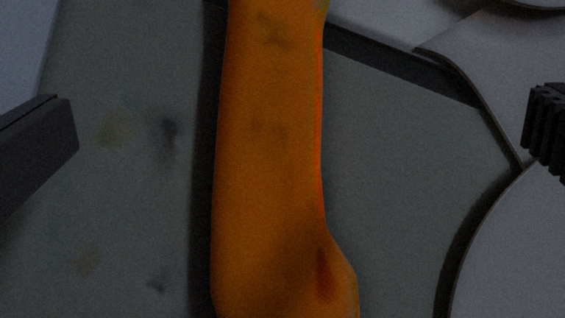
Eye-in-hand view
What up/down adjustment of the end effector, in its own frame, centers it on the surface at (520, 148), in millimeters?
Down by 30 millimeters.
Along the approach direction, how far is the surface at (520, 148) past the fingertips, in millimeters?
56 millimeters.
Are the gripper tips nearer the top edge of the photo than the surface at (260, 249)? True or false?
True.
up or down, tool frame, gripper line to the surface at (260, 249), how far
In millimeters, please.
Down by 51 millimeters.
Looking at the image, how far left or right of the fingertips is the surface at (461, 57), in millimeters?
Right by 56 millimeters.
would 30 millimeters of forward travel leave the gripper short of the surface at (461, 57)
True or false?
True.
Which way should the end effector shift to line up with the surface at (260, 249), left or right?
Left.
